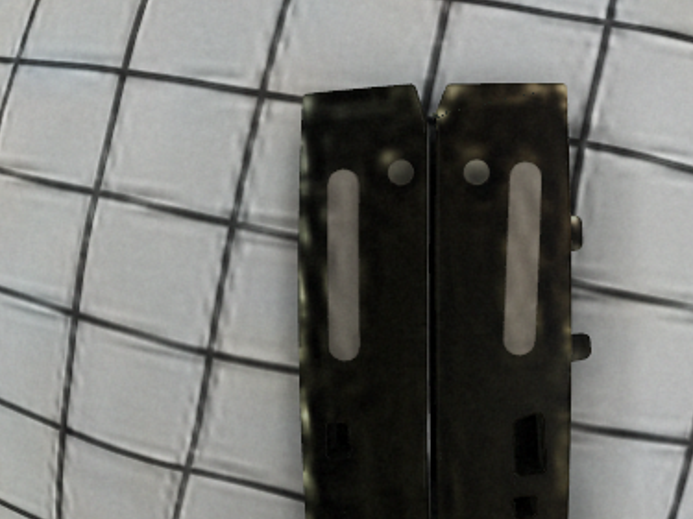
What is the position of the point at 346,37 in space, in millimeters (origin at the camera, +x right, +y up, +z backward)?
(-1, 62, -173)

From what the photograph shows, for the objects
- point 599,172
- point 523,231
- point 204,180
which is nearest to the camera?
point 523,231

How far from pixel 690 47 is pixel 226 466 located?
0.18m

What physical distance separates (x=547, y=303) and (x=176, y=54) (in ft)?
0.42

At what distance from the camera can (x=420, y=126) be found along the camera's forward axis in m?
0.14

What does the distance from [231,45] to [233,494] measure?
0.426ft

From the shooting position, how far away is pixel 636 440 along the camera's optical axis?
15.7cm

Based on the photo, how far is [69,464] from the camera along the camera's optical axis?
7.43 inches

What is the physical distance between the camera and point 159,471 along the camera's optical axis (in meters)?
0.18

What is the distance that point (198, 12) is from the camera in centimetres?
18.2

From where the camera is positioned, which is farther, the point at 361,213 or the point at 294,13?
the point at 294,13

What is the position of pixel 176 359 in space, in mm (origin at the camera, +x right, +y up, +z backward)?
(-50, -29, -181)

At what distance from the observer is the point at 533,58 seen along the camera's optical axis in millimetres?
164

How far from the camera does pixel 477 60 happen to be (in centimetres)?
16.6

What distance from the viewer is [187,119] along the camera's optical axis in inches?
7.15

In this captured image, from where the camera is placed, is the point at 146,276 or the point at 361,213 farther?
the point at 146,276

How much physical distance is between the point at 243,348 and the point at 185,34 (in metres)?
0.09
